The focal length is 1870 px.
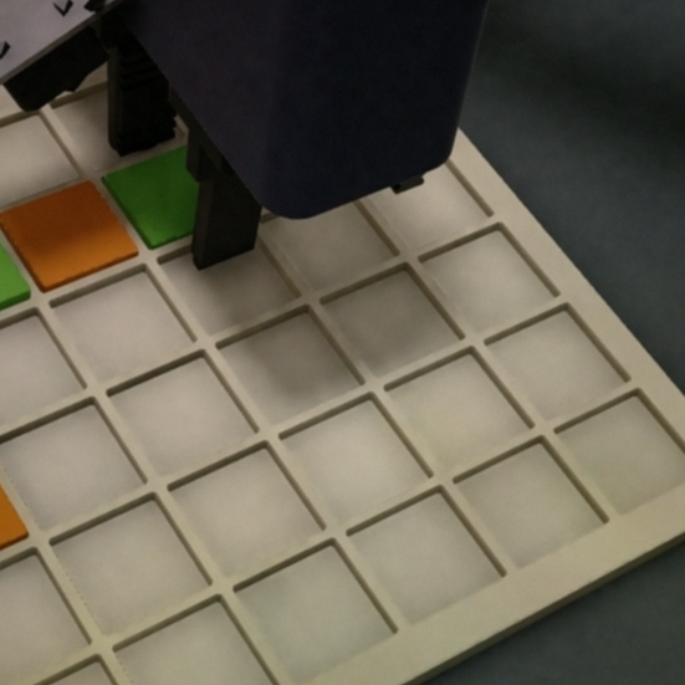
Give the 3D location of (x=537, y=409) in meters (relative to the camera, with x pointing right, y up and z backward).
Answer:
(0.048, -0.016, -0.457)

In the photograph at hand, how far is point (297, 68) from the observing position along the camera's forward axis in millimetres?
346

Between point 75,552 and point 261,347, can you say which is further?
point 261,347

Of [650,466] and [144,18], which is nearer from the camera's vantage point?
[144,18]

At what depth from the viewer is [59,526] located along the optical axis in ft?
1.369

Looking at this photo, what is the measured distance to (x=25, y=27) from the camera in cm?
39.5

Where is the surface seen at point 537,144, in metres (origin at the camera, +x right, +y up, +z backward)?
(0.054, 0.054, -0.516)

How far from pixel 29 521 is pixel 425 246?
0.128 meters

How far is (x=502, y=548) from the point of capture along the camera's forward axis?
431 mm

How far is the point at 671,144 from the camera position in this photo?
0.522 metres

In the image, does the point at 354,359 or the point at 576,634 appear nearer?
the point at 576,634

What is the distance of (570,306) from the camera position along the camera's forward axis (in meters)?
0.474

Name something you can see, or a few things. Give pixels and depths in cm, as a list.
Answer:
- orange square tile [76, 224]: 46.8 cm

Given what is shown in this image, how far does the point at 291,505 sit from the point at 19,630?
0.069m

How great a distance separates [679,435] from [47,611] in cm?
15.7

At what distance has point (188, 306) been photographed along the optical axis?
1.519 feet

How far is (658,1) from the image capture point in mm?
558
